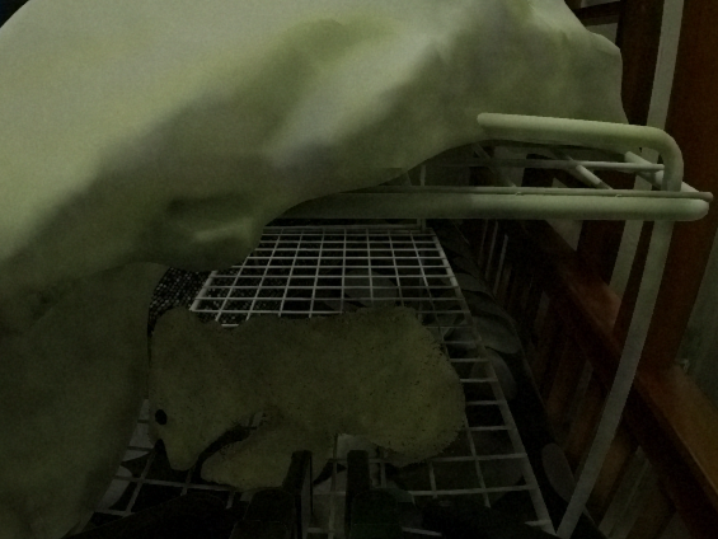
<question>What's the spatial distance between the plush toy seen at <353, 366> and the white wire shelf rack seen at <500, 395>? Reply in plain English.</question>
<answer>Estimated: 13.3 centimeters.</answer>
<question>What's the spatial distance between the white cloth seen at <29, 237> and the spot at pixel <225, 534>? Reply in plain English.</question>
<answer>Estimated: 9.3 centimeters.</answer>
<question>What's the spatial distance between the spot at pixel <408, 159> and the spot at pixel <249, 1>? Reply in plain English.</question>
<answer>Estimated: 4.5 centimeters.</answer>
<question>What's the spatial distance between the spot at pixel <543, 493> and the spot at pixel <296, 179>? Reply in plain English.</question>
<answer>Estimated: 44.5 centimeters.</answer>
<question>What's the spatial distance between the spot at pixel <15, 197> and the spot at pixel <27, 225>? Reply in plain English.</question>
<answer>Estimated: 0.5 centimeters.</answer>
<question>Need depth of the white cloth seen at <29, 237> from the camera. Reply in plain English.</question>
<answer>The depth is 7.3 centimeters.</answer>
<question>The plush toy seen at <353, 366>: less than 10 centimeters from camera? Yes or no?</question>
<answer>no</answer>
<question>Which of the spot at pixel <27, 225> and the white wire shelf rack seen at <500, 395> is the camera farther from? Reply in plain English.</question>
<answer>The white wire shelf rack seen at <500, 395> is the farther one.</answer>
